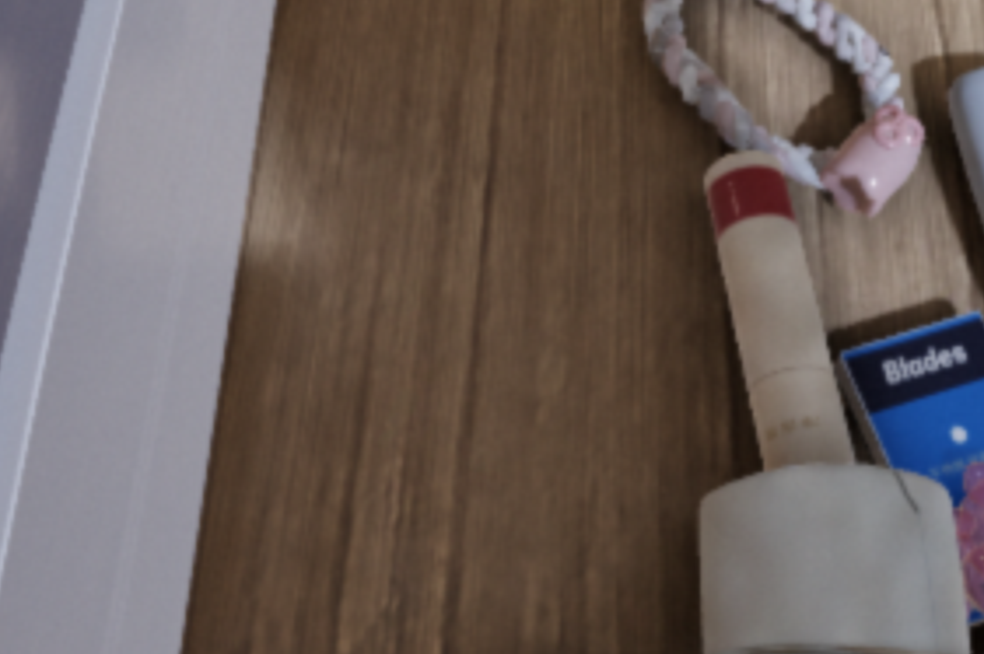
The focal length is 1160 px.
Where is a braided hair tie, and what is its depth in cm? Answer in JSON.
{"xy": [873, 180], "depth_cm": 22.0}
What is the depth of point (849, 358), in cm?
21.2
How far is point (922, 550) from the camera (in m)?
0.17
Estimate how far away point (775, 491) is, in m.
0.17
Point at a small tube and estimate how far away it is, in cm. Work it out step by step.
Pixel: (789, 414)
Endpoints: (732, 320), (815, 303)
Size in pixels = √((815 - 732)² + (320 - 303)²) = 85 px
Actual size ≈ 1.5 cm
Depth = focal length · actual size / size in pixels = 1160 · 1.5 / 85 = 20.5 cm
